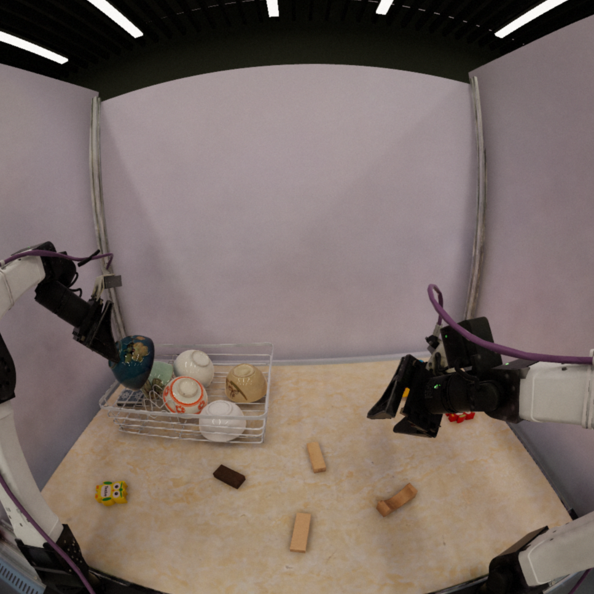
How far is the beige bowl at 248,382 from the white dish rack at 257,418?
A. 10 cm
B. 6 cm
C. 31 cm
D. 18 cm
D
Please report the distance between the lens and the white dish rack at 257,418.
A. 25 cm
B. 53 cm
B
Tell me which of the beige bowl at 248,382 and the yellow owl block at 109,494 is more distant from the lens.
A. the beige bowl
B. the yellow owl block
A
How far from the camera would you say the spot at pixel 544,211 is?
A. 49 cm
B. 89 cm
A
